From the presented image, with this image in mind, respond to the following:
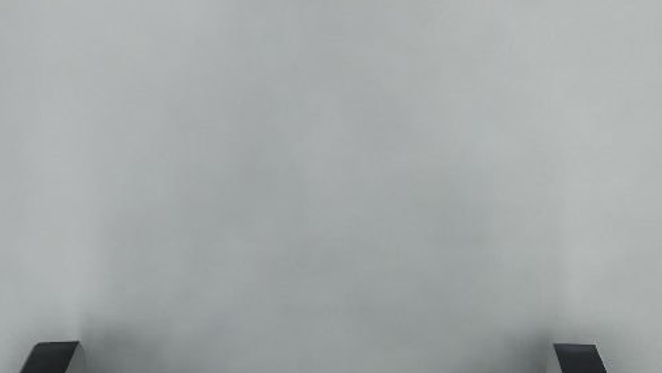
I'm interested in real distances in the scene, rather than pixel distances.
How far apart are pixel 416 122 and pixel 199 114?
3.0cm

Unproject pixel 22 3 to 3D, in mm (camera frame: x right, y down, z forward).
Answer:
(-42, -25, 154)

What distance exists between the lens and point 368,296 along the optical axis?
16.1cm

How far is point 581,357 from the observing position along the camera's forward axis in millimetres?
149

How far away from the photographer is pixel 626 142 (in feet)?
0.515

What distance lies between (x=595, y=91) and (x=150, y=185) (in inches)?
2.47

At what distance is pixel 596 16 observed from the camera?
0.154m

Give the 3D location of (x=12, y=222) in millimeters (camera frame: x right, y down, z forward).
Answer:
(-45, 5, 160)

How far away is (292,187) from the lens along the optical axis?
0.159 m

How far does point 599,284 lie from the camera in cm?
16.1

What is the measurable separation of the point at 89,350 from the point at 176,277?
0.055 ft

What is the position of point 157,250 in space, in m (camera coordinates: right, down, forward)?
(-0.024, 0.009, 0.161)

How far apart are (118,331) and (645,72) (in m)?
0.082

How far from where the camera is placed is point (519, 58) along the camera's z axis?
155 millimetres

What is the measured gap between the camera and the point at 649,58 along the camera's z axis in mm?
155

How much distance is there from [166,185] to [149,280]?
14 millimetres

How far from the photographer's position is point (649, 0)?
0.503 feet
